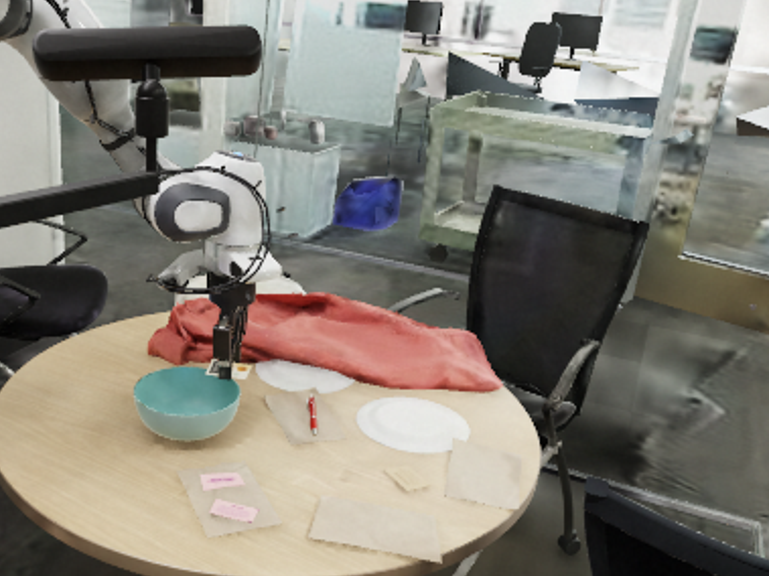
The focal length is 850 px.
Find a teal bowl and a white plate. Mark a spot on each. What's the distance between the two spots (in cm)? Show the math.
Teal bowl: pixel (197, 398), depth ≈ 143.6 cm
White plate: pixel (421, 420), depth ≈ 143.0 cm
Difference across the image ≈ 37.9 cm
Depth difference = 143.6 − 143.0 = 0.6 cm
Distance = √(difference across the image² + depth difference²) = √(37.9² + 0.6²) = 37.9 cm
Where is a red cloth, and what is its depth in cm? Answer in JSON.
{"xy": [305, 339], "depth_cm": 159.3}
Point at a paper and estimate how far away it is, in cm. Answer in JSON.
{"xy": [244, 497], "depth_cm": 120.2}
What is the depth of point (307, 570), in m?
1.068
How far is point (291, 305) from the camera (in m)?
1.763
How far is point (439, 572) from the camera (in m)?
2.207
